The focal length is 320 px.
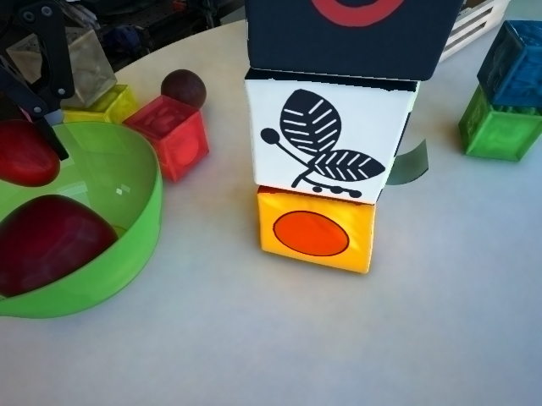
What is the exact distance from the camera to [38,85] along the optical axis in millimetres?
212

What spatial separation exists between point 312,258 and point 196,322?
10.1 centimetres

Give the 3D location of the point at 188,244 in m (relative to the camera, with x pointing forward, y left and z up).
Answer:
(0.278, 0.072, -0.036)

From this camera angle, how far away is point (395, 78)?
0.131 metres

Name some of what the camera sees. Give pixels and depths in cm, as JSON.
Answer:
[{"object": "green block", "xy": [480, 138], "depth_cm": 32.2}, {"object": "patterned cube", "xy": [301, 133], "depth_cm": 15.9}]

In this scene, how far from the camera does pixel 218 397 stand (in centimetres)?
20.4

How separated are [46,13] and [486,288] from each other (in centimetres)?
34.7

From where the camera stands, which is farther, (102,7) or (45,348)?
(102,7)

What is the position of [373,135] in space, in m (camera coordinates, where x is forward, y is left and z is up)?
(0.153, -0.050, 0.032)

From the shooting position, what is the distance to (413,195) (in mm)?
305

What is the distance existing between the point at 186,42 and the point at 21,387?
0.506m

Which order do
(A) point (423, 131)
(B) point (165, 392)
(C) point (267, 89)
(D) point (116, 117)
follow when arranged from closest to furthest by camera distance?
(C) point (267, 89) < (B) point (165, 392) < (D) point (116, 117) < (A) point (423, 131)

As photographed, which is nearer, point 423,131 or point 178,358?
point 178,358

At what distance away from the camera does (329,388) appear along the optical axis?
0.672 ft

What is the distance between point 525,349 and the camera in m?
0.216

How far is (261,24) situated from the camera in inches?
4.94

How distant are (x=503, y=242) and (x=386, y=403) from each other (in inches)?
6.71

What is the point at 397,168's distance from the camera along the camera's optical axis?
0.701 ft
